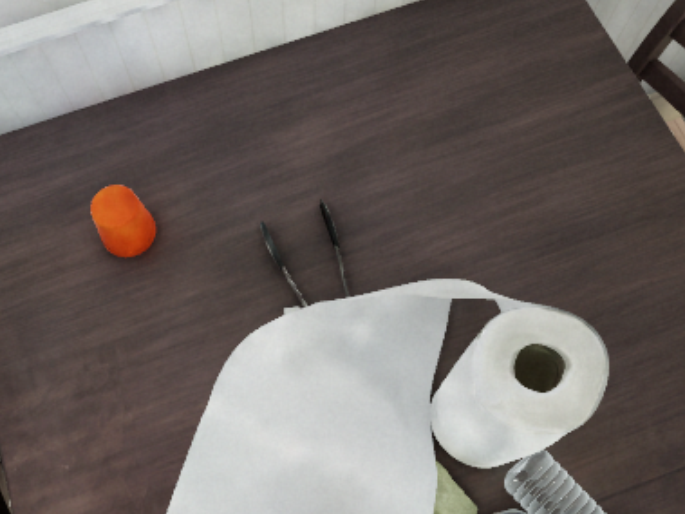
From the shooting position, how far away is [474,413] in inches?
27.72

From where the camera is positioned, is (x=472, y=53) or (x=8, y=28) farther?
(x=472, y=53)

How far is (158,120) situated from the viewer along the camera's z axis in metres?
1.085

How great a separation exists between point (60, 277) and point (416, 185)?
19.89 inches

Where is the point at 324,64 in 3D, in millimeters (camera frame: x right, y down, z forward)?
(-29, -286, 1128)

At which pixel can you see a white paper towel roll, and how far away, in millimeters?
(313,466), 816 millimeters

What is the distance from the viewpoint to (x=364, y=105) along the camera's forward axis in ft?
3.619

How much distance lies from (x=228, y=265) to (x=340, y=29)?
16.20 inches

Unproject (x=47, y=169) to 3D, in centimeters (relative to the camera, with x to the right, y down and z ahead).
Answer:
(-42.7, -12.7, 105.0)

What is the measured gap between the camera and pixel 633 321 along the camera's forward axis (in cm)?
99.8

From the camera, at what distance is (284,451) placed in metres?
0.808

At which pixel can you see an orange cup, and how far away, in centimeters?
(132, 237), 96.6 centimeters

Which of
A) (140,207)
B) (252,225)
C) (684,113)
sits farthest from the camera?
(684,113)

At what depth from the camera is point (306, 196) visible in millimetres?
1047

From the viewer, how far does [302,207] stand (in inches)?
40.98

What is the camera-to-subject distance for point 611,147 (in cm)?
108.9

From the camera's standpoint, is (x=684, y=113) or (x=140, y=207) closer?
(x=140, y=207)

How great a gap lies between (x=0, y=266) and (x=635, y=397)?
837mm

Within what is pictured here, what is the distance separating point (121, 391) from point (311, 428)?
272 mm
